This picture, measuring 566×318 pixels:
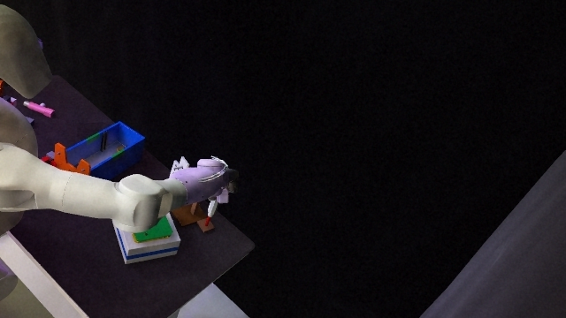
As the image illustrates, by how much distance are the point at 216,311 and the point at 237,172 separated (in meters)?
1.073

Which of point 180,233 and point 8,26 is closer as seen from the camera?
point 8,26

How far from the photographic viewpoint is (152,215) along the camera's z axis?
1089mm

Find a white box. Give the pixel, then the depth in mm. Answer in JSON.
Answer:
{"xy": [153, 247], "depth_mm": 1484}

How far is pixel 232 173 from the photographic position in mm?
1481

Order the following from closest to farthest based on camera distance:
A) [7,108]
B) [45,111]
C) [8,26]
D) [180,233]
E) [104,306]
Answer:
[8,26]
[7,108]
[104,306]
[180,233]
[45,111]

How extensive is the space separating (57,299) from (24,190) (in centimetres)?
127.6

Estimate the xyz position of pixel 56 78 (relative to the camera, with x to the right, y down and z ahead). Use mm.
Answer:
(-997, -356, 2050)

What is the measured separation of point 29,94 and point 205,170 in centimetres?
47.2

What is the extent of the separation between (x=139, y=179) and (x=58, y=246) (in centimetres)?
54.4

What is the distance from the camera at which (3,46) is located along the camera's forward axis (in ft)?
3.309

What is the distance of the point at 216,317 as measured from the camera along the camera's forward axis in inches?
89.87

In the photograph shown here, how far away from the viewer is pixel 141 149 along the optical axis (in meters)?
1.801

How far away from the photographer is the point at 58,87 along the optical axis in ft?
6.587

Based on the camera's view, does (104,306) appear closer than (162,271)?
Yes

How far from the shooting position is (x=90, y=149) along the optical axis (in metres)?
1.717

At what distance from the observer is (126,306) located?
1376mm

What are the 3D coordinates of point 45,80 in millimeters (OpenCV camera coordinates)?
(-584, -192, 1146)
